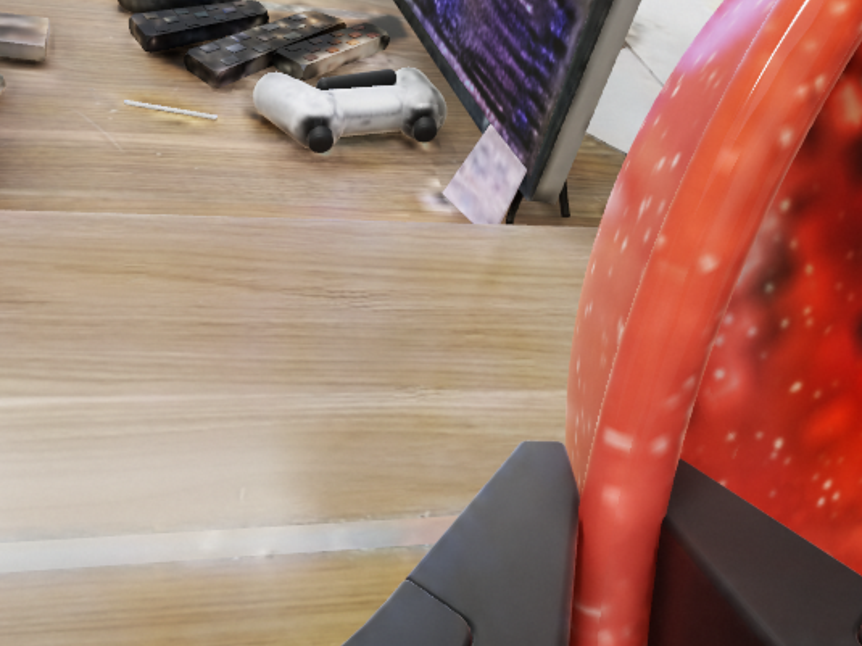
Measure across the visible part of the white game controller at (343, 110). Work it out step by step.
Actual size ≈ 15.4 cm
Endpoints: (261, 114), (446, 107)
Size in the image = √((446 − 261)² + (114 − 107)²) = 185 px
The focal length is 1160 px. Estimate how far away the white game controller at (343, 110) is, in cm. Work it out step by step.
Depth = focal length × actual size / size in the image = 1160 × 15.4 / 185 = 96.6 cm
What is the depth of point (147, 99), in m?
0.972
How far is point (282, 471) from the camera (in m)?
0.576
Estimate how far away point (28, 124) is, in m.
0.907
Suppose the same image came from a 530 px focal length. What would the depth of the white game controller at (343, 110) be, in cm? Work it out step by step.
Depth = focal length × actual size / size in the image = 530 × 15.4 / 185 = 44.1 cm
